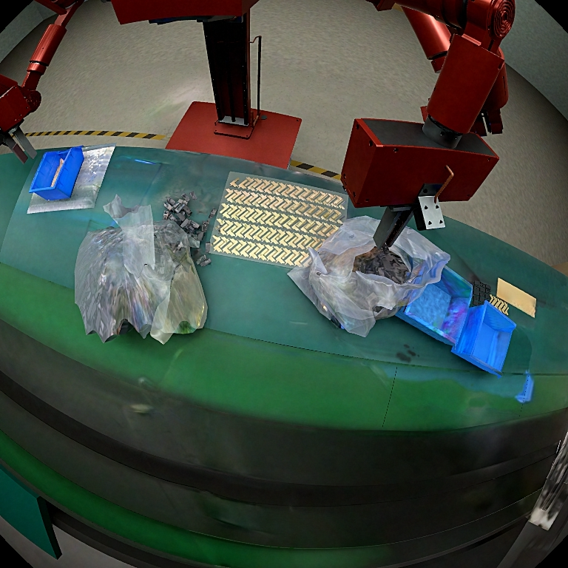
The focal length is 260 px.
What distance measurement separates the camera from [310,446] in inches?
17.57

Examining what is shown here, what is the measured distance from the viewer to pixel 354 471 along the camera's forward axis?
443mm

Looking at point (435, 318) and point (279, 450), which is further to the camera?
point (435, 318)

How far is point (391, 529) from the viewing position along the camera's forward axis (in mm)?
420

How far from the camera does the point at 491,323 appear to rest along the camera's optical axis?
47.7cm

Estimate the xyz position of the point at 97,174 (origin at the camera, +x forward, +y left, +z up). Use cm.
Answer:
(46.2, 43.3, 25.6)

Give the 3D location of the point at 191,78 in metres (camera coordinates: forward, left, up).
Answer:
(1.355, 0.648, 1.450)

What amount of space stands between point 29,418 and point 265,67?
222.5cm

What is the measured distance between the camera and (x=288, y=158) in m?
1.018

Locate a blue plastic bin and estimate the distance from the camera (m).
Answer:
(55, 193), 0.410 m

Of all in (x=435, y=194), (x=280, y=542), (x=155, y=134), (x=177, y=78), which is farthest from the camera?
(x=177, y=78)

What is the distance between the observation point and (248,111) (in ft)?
2.949

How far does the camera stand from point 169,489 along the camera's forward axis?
0.403m

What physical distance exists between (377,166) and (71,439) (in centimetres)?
76.8

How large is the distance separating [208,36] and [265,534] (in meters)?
1.367

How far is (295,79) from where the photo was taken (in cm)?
141.2

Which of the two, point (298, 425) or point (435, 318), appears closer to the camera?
point (298, 425)

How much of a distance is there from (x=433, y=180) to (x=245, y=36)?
2.541ft
